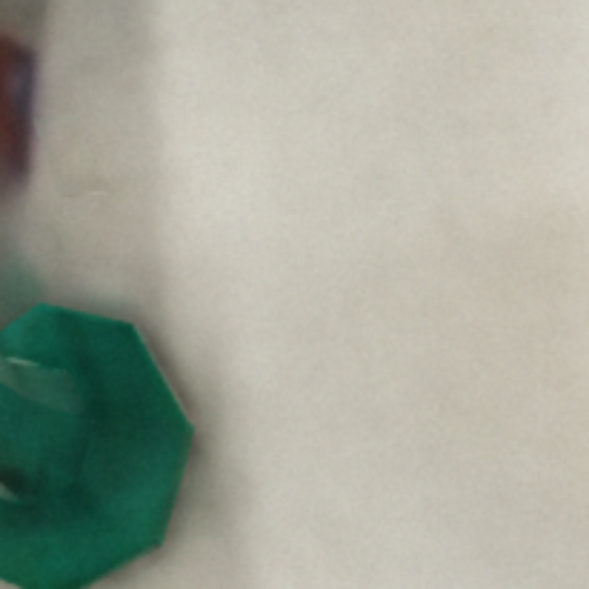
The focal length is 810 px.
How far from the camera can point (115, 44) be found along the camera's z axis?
1.536ft

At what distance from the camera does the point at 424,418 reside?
1.173ft

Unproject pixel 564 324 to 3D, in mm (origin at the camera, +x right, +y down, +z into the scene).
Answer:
(104, 11, 361)

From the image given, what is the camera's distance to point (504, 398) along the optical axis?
0.355m

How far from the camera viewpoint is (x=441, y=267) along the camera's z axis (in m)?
0.380

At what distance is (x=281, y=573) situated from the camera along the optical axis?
345mm

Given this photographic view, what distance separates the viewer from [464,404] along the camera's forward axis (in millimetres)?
357

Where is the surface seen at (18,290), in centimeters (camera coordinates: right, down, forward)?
(-14.9, -0.2, 42.0)

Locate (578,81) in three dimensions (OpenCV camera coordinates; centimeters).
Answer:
(12.3, -9.7, 39.9)

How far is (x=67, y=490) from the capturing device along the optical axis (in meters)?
0.344

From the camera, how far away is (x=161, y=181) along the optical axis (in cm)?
42.6

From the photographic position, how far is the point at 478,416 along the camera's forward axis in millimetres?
354
